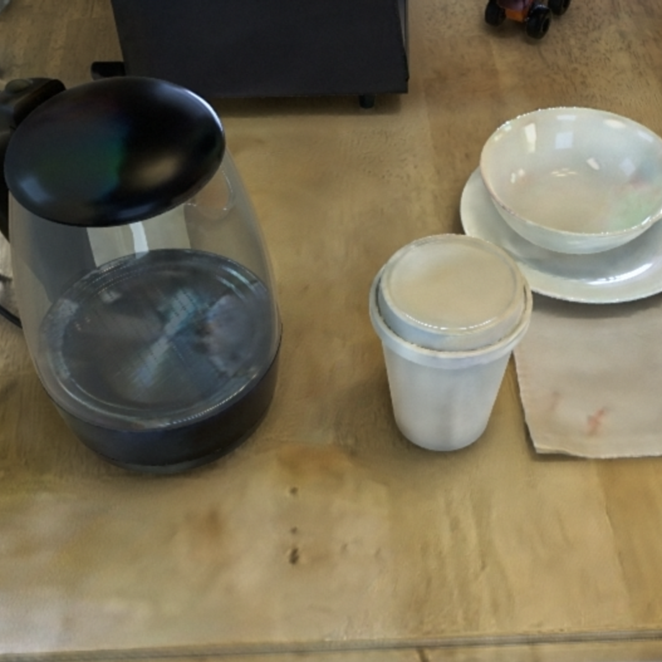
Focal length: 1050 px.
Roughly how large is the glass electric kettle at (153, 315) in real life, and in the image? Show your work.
True span ≈ 22.6 cm
Endpoints: (77, 85), (201, 457)
Apparent span = √((201 − 77)² + (457 − 85)²) = 392 px
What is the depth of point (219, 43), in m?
0.823
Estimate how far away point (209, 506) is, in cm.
64.4
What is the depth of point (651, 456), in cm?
63.6
